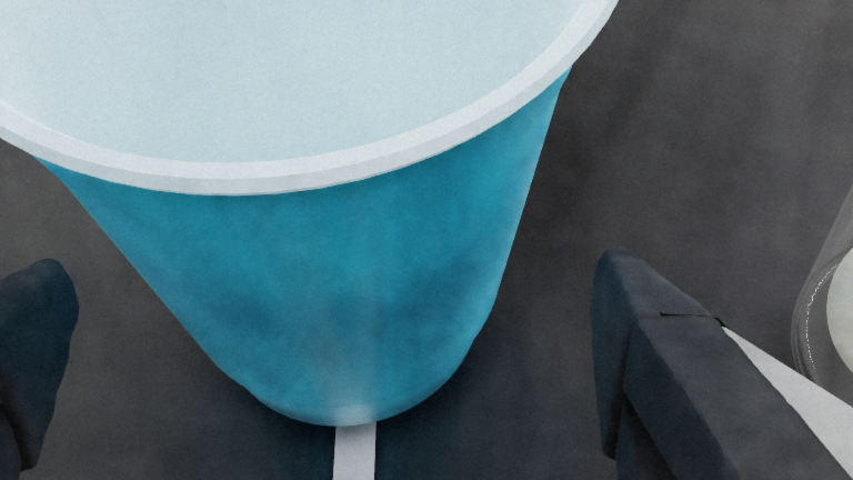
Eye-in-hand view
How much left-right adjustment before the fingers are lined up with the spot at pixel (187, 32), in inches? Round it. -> left 1
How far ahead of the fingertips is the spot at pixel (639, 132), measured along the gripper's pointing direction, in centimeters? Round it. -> 10
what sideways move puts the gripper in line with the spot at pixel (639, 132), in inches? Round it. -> right 3
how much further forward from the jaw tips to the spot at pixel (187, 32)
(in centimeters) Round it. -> 5
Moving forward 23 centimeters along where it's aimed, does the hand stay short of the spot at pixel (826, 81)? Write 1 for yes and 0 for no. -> 0
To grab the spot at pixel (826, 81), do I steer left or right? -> right
